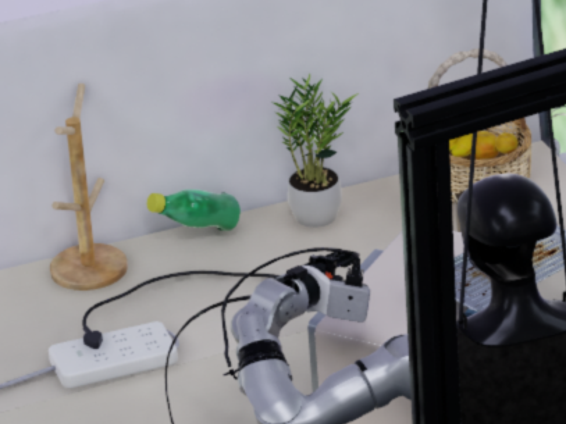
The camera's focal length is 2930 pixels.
The point at (278, 3) sits 4.51 m from the camera.
From the lens, the white power strip seen at (103, 364) is about 4.27 m away.
Taking depth into account, the white power strip seen at (103, 364) and the point at (422, 146) are 1.56 m apart.
In camera coordinates, the point at (257, 185) has a depth of 4.66 m.
Looking at the wooden mug tree stand seen at (86, 266) and the point at (422, 146), the one further back is the wooden mug tree stand seen at (86, 266).
The depth of the green potted plant seen at (323, 193) is 4.58 m.
